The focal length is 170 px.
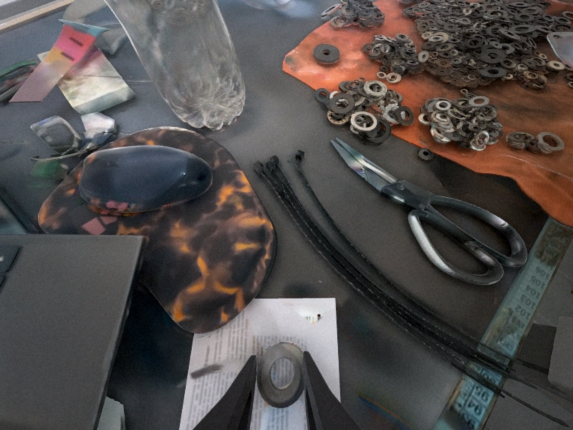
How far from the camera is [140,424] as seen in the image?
113mm

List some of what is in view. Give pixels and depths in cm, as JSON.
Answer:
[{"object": "scissors", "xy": [403, 192], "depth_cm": 16.0}, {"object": "clear plastic water bottle", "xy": [199, 71], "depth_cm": 13.6}]

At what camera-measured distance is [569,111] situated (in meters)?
0.20

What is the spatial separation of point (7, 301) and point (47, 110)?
0.23 m

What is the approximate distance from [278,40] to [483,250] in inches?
13.64

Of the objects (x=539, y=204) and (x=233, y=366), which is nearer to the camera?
(x=233, y=366)

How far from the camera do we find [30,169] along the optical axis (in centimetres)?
17.8

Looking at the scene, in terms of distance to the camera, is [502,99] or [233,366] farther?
[502,99]

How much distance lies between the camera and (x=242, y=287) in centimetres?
12.8

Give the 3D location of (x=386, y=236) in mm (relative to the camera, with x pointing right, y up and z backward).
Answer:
(89, -19, -155)

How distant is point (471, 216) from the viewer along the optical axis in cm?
16.1

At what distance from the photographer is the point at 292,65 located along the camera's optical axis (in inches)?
9.09

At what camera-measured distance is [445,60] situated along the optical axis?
0.726 ft

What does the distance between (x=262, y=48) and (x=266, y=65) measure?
0.117 feet

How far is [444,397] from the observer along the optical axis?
118 mm

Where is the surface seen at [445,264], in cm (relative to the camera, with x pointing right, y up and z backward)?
(12.7, -4.0, -13.9)

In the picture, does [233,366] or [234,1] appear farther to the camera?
[234,1]

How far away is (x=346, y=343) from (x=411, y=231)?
108mm
